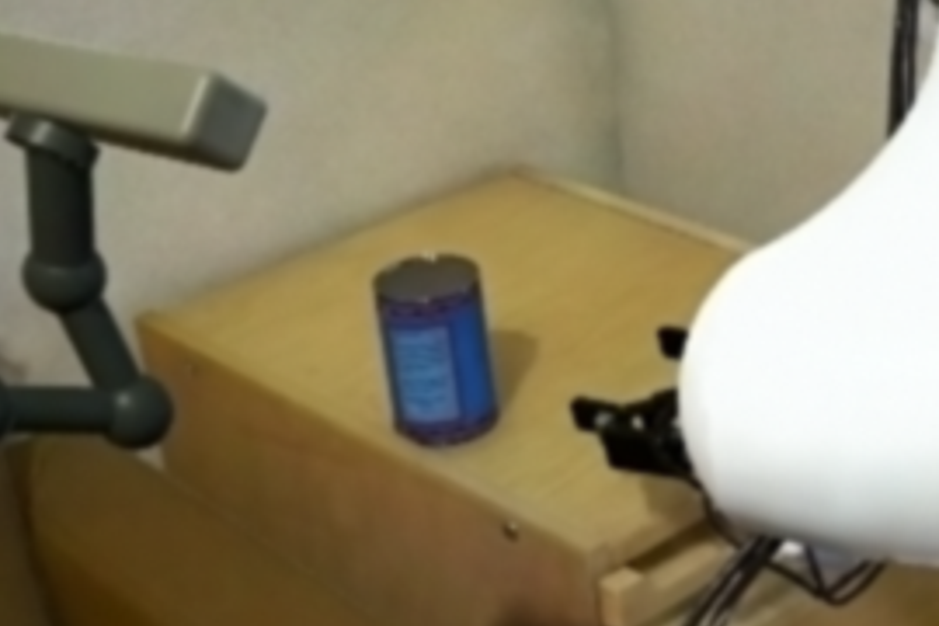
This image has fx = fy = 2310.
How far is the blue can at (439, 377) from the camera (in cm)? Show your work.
Physical span ~ 13.3 cm
Edges: (423, 257), (449, 444)
Span in the image = sqrt((449 - 423)**2 + (444 - 257)**2) = 189 px
Depth = focal length * physical span / span in the image = 2310 * 13.3 / 189 = 162.6 cm
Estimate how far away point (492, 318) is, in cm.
179.0
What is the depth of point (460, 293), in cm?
157.2
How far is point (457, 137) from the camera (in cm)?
200.6
